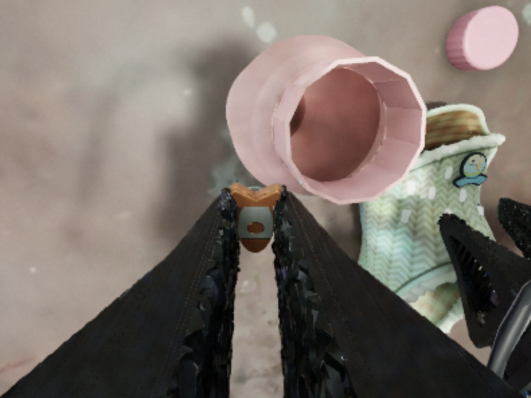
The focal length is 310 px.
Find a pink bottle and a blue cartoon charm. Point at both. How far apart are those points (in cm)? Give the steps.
Pink bottle: pixel (355, 128), depth ~ 18.3 cm
Blue cartoon charm: pixel (473, 171), depth ~ 25.6 cm
Gap across the image ~ 12.4 cm
Depth gap = 25.6 - 18.3 = 7.3 cm
Total distance = sqrt(gap across the image**2 + depth gap**2) = sqrt(12.4**2 + 7.3**2) = 14.4 cm
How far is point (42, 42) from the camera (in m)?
0.26
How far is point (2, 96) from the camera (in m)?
0.27
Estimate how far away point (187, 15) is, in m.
0.27
